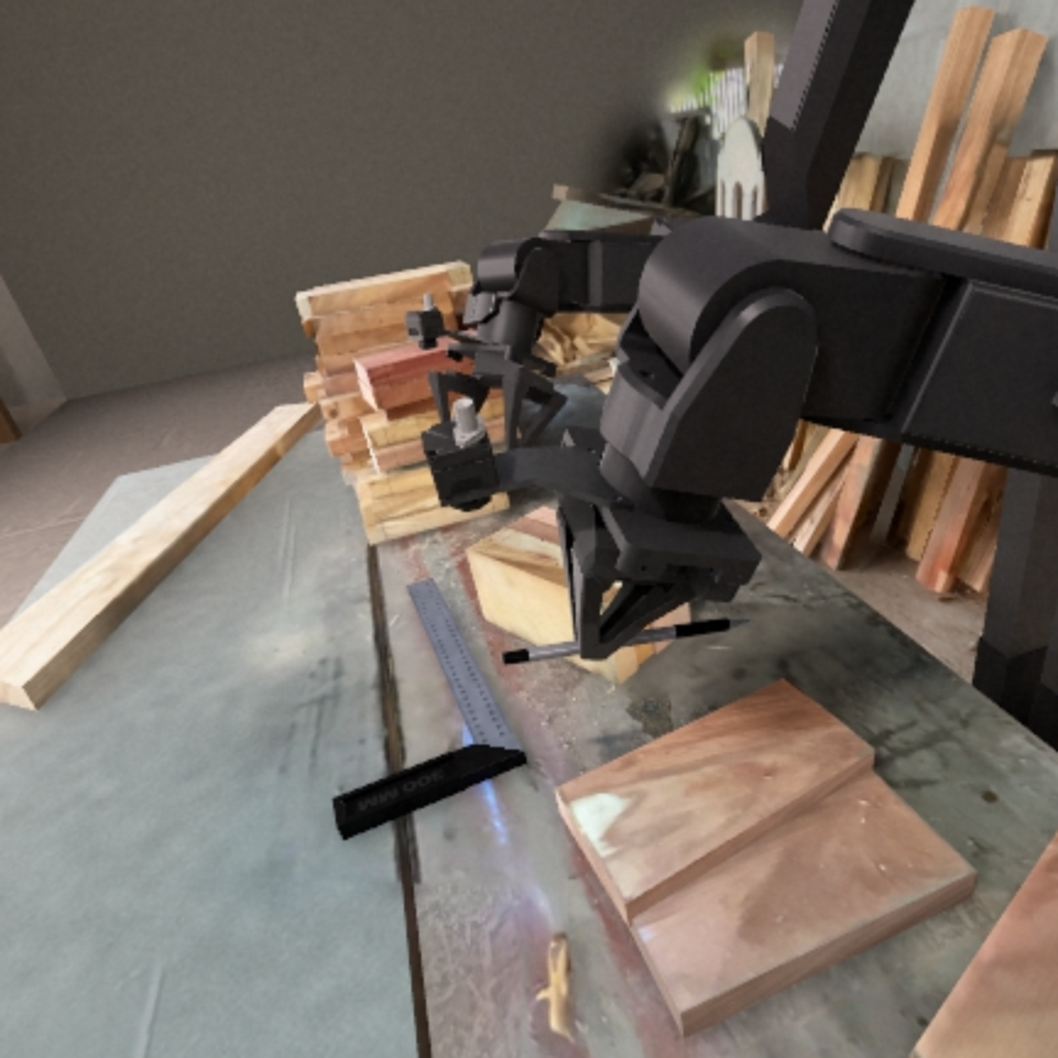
- What would a ruler say the pinkish brown block at [814, 902] is, lengthwise? [inches] Reply in plain English.
- Approximately 7.1 in.
- Can you estimate how far the long pale beam at [104, 591] is from the pinkish brown block at [814, 902]? [inches] Reply in plain English.
- 32.0 in
- distance from camera to the pinkish brown block at [814, 902]? [inches] Reply in plain English.
- It's 15.8 in away.
